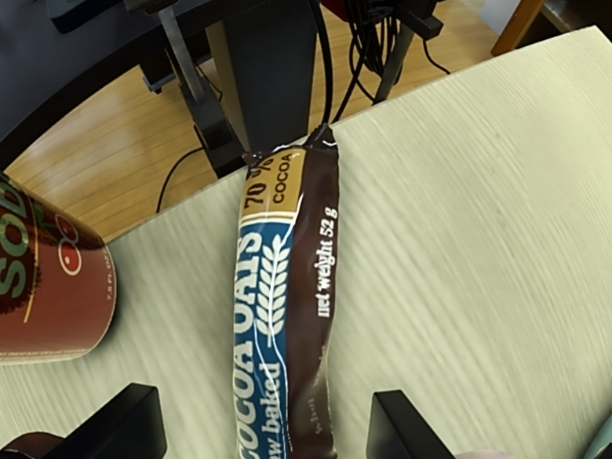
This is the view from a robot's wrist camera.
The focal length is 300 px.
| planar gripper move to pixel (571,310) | right by 15 cm, then up by 1 cm |
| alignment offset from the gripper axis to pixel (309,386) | right by 1 cm, then up by 1 cm |
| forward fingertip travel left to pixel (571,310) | 3 cm |
